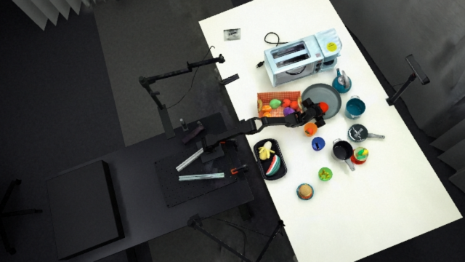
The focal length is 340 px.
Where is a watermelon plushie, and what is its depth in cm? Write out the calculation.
Position in the image: (272, 167)
Edge pixels: (270, 175), (278, 156)
Apparent span = sqrt((278 - 270)^2 + (175 - 156)^2) = 21 px
Physical span: about 12.6 cm
Depth = focal length * physical span / apparent span = 340 * 12.6 / 21 = 204.0 cm
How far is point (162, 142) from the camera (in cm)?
215.9
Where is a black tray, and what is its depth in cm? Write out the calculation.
Position in the image: (265, 165)
Edge pixels: (263, 139), (276, 179)
Apparent span = sqrt((276 - 263)^2 + (179 - 139)^2) = 42 px
Physical span: about 25.7 cm
Depth = focal length * physical span / apparent span = 340 * 25.7 / 42 = 208.0 cm
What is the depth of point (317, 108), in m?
1.944
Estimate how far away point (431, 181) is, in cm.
191.5
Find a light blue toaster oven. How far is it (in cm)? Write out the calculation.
Position in the image: (317, 49)
Edge pixels: (266, 70), (342, 45)
Apparent span = sqrt((342 - 266)^2 + (70 - 45)^2) = 80 px
Physical span: about 47.3 cm
Depth = focal length * physical span / apparent span = 340 * 47.3 / 80 = 201.0 cm
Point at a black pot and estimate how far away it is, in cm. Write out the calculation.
Position in the image: (338, 153)
Edge pixels: (340, 161), (350, 144)
Apparent span = sqrt((350 - 340)^2 + (161 - 144)^2) = 20 px
Physical span: about 11.5 cm
Depth = focal length * physical span / apparent span = 340 * 11.5 / 20 = 195.5 cm
